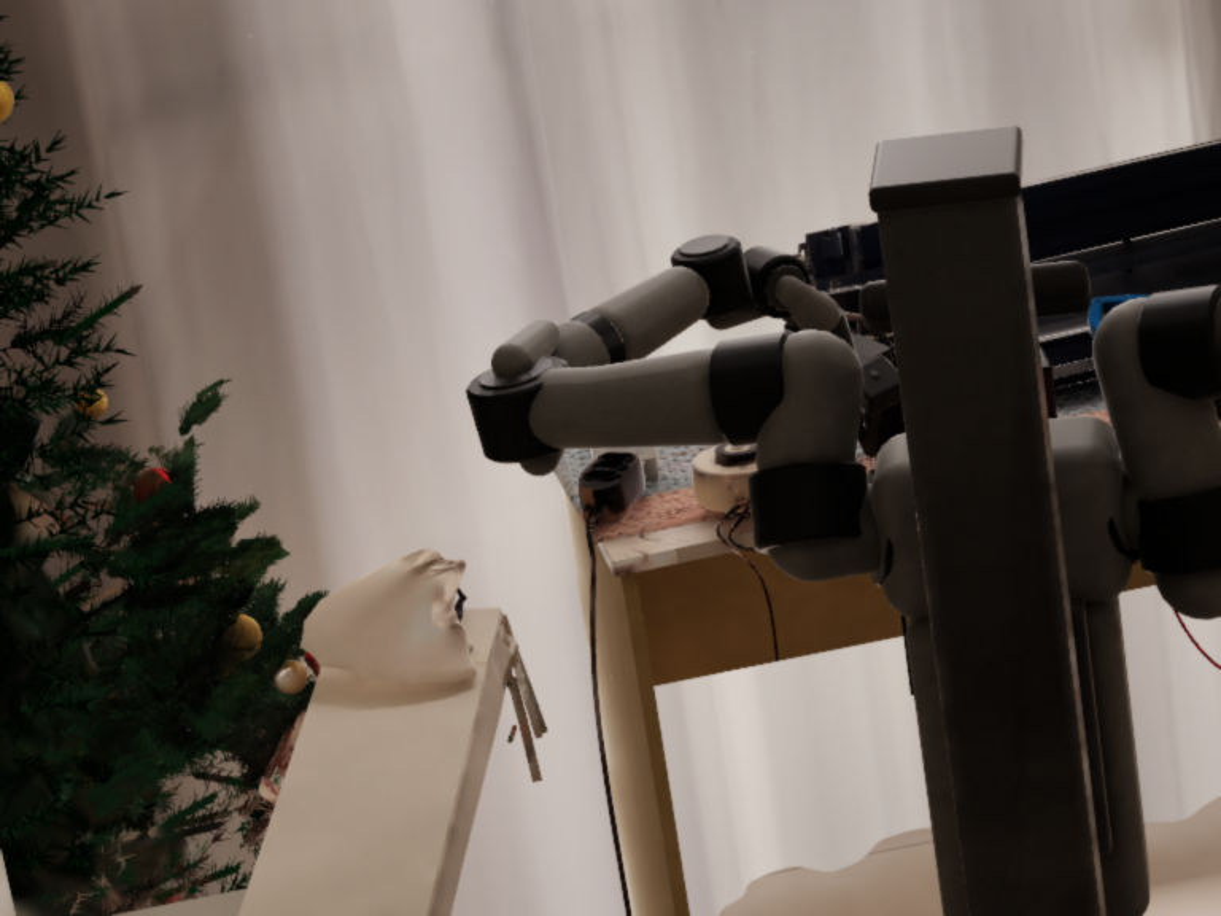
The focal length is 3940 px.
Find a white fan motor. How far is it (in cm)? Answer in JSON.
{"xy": [714, 489], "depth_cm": 357.7}
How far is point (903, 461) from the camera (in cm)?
312.0
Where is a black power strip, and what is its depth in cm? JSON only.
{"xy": [620, 471], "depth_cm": 365.5}
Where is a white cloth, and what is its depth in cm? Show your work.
Position in the image: (422, 621)
Edge pixels: (303, 629), (455, 613)
Span in the image = √((455 − 303)² + (629 − 613)²) = 153 px
True span ≈ 14.4 cm
Depth = focal length × true span / span in the image = 3940 × 14.4 / 153 = 370.8 cm
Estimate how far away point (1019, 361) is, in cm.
289.8
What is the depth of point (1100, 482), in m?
3.082
